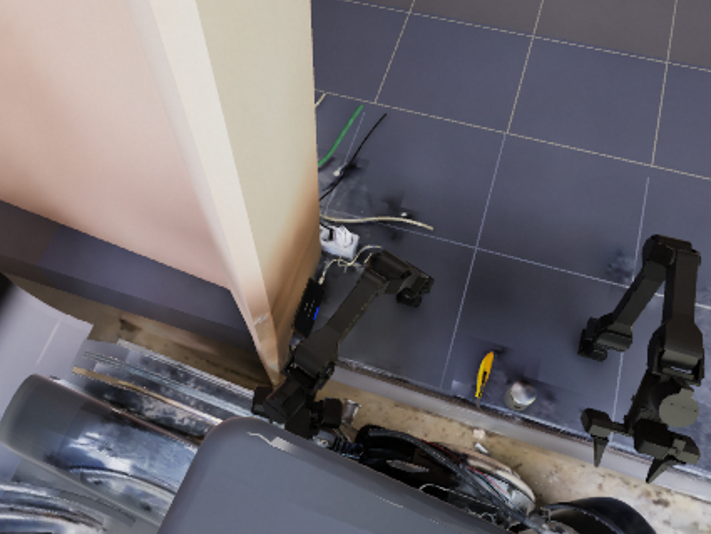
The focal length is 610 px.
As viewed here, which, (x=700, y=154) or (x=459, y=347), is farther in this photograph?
(x=700, y=154)

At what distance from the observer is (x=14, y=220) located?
169.0 centimetres

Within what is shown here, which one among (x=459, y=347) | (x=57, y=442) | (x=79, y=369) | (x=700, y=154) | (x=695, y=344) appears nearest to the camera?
(x=695, y=344)

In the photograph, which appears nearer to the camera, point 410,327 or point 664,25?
point 410,327

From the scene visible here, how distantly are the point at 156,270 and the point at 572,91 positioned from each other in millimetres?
1355

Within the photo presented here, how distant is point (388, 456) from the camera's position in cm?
115.8

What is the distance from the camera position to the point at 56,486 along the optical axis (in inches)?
50.42

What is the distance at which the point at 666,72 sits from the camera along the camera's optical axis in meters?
1.992

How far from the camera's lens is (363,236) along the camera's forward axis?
169.6 centimetres

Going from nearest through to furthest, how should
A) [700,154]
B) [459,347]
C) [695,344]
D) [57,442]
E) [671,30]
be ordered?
[695,344], [57,442], [459,347], [700,154], [671,30]

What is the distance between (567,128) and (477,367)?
0.810 m

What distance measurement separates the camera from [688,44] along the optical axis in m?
2.048

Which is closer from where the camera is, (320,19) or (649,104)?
(649,104)

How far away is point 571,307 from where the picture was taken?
161.6 cm

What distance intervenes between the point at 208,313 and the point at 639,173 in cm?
126.6

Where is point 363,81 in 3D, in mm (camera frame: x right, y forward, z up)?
(21, 1958, 582)

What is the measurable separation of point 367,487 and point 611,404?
0.892 meters

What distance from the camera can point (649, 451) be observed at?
105.6 cm

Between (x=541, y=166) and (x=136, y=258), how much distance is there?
1.178 metres

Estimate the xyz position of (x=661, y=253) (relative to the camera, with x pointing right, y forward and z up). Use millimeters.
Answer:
(571, 1212, 23)

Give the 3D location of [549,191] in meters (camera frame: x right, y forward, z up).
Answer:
(0.537, 1.779, 0.207)

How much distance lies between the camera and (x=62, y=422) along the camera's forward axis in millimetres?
1240

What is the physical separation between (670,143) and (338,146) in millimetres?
948
